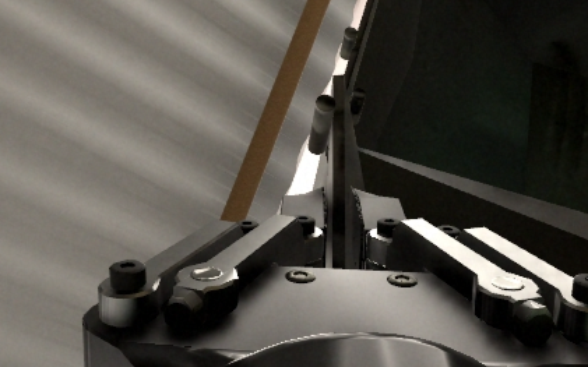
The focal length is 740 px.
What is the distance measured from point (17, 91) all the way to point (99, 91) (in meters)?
0.18

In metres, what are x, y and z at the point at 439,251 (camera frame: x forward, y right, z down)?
(0.142, 0.028, 0.013)

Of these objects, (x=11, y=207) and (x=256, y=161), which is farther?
(x=256, y=161)

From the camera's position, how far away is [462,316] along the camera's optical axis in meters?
0.13

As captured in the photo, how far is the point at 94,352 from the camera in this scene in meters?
0.12

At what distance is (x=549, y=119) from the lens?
2.410ft

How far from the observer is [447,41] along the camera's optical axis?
60.5 centimetres

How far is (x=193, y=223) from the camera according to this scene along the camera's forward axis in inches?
70.57

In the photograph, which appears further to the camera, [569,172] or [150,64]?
[150,64]

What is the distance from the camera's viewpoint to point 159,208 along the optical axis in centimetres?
174.4

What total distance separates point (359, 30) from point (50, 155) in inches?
54.28

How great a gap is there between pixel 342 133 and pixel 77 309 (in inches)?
59.04

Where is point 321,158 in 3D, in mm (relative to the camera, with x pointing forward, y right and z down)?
(318, 12, -11)

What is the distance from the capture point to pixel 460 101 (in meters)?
0.62

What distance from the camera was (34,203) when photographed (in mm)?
1564

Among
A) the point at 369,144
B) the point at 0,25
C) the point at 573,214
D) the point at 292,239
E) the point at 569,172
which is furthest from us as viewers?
the point at 0,25

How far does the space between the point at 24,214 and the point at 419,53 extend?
120.9 centimetres

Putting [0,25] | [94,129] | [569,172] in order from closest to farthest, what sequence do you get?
1. [569,172]
2. [0,25]
3. [94,129]

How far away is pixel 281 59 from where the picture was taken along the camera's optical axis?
1.95 meters

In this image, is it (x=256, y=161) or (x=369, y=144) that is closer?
(x=369, y=144)

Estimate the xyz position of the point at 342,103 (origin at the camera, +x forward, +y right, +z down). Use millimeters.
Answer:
(227, 15, -25)

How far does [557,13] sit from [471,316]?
636 millimetres

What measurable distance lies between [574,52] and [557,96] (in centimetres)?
5.0
